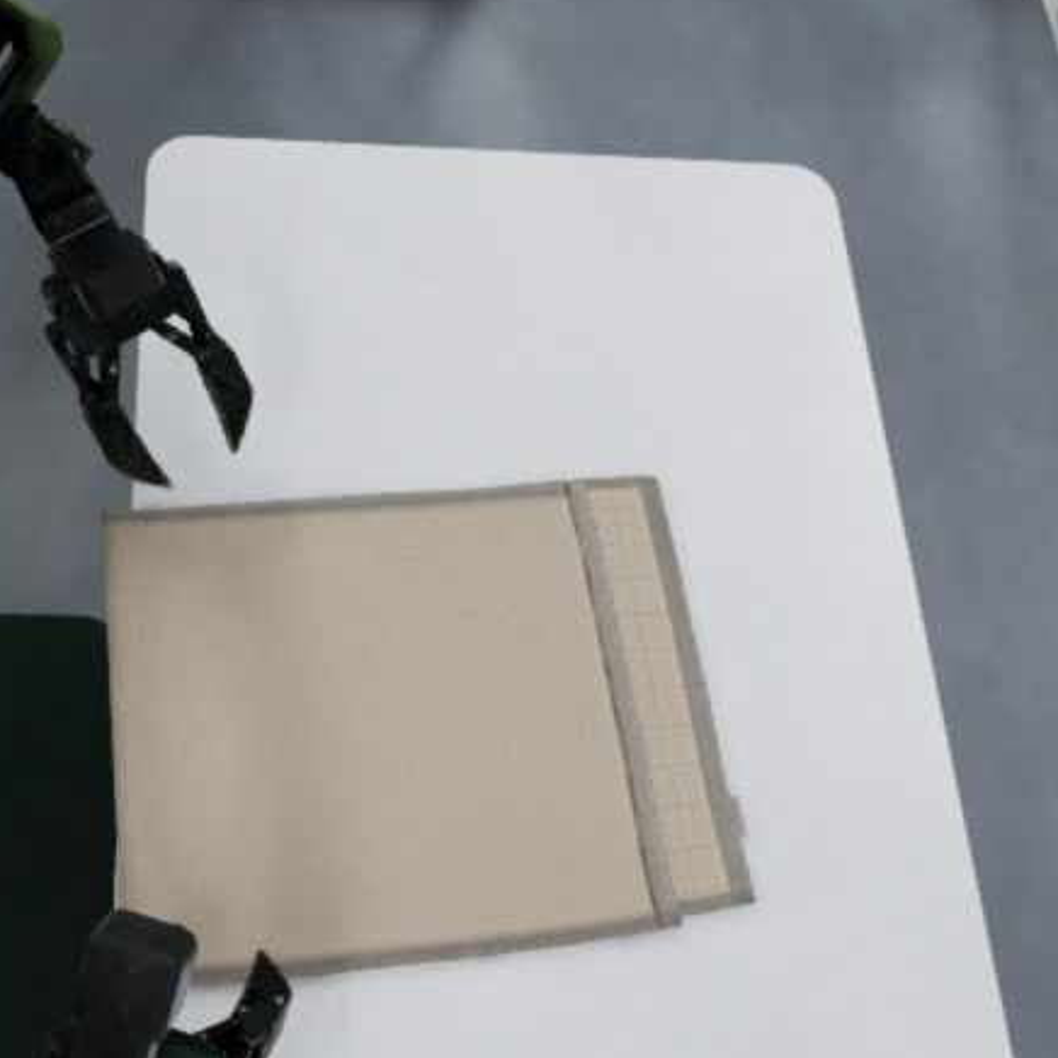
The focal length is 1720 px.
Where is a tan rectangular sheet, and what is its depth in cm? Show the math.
Location: (401, 649)
Edges: (114, 750), (710, 710)
Size in the image = sqrt((710 - 114)**2 + (750 - 710)**2) = 597 px
Actual size ~ 42.4 cm
Distance from the camera = focal length * actual size / size in the image = 1720 * 42.4 / 597 = 122.2 cm
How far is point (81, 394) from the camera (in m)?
1.173
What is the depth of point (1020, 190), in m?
2.644
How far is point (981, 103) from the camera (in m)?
2.727
